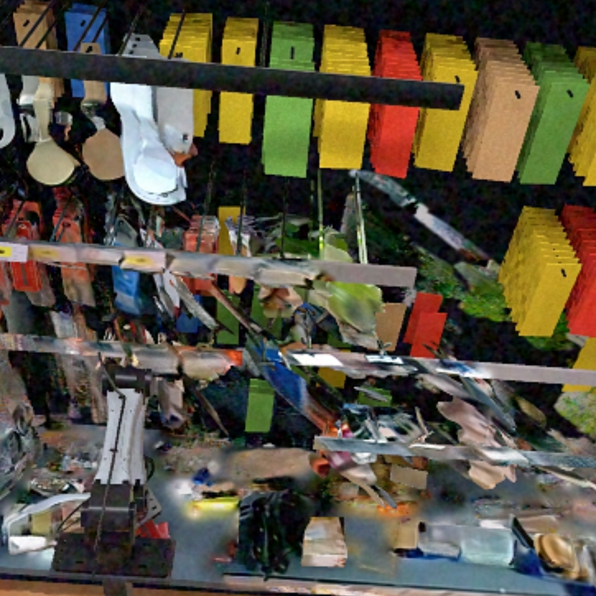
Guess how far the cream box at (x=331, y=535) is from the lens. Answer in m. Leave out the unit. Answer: 1.84
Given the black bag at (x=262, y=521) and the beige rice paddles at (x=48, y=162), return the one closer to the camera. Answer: beige rice paddles
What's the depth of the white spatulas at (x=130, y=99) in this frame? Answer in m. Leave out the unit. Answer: 1.20
